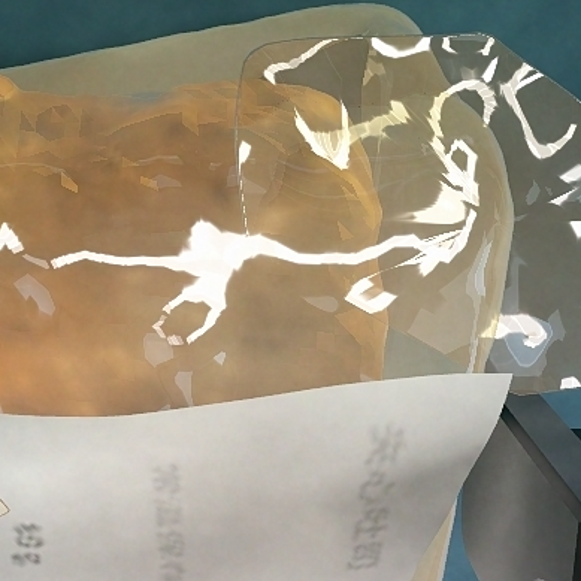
point column 544, row 44 offset from fingertips - 6 cm right / 5 cm up / 2 cm forward
